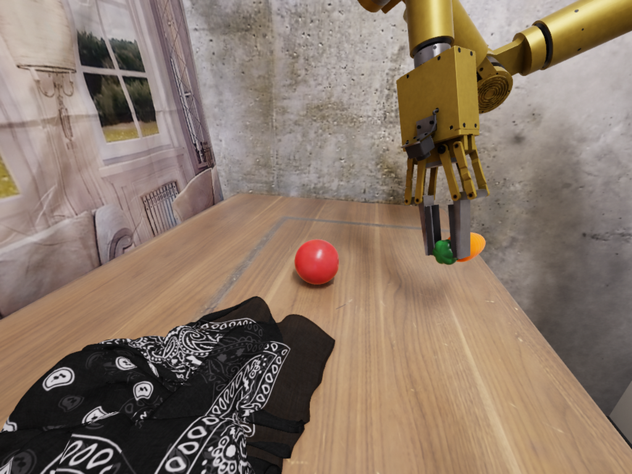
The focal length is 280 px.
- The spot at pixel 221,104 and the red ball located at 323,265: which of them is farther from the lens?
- the spot at pixel 221,104
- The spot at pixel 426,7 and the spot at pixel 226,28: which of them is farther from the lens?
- the spot at pixel 226,28
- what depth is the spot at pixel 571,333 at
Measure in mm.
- 1005 millimeters
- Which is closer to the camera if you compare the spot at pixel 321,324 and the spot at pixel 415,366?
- the spot at pixel 415,366
